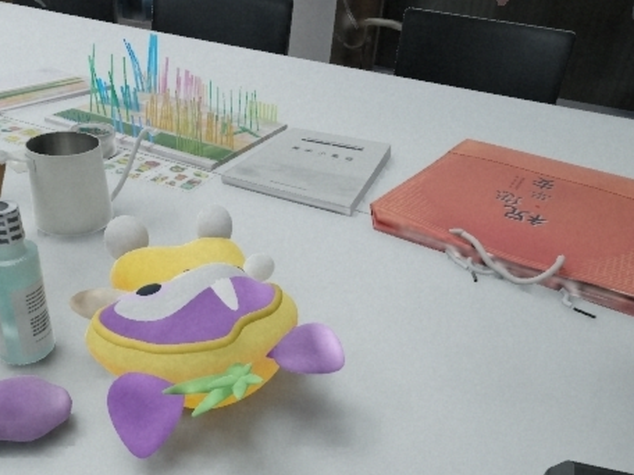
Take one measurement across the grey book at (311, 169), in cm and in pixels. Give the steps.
Actual size ~ 18.0 cm
Edges: (244, 158), (373, 180)
Size in the image = sqrt((373 - 244)**2 + (180 - 158)**2) = 131 px
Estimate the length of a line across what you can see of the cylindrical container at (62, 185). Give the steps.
Actual size ~ 11.4 cm
Edges: (57, 132), (68, 236)
Size in the image = sqrt((68 - 57)**2 + (236 - 132)**2) = 105 px
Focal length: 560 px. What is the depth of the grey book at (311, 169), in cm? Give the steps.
Depth = focal length * actual size / size in the image = 560 * 18.0 / 131 = 76.9 cm
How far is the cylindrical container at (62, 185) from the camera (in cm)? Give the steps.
Depth = focal length * actual size / size in the image = 560 * 11.4 / 105 = 60.8 cm
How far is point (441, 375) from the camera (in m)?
0.45
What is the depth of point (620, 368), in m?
0.48
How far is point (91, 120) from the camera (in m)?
0.86
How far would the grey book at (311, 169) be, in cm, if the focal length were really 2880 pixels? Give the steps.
Depth = focal length * actual size / size in the image = 2880 * 18.0 / 131 = 395.7 cm
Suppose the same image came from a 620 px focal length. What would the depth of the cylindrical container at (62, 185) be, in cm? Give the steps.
Depth = focal length * actual size / size in the image = 620 * 11.4 / 105 = 67.3 cm
